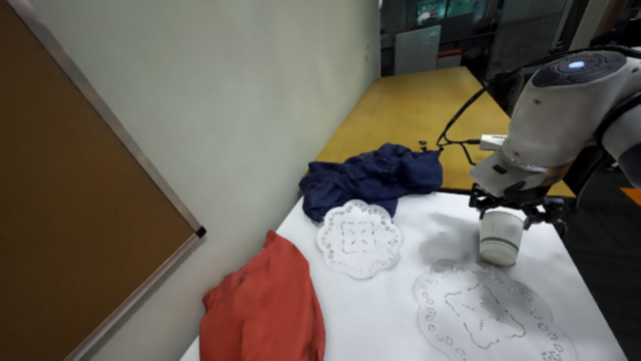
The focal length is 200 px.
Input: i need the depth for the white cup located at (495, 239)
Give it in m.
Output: 0.465 m
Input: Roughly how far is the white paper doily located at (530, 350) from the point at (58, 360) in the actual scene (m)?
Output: 0.753 m
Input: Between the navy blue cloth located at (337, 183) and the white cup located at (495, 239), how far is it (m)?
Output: 0.461 m
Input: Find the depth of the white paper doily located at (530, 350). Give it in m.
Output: 0.354 m
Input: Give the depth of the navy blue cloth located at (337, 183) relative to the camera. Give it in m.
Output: 0.750 m
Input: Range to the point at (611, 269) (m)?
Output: 1.044 m
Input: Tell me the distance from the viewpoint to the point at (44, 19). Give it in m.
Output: 0.273 m
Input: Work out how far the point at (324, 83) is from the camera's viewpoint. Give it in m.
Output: 1.120 m
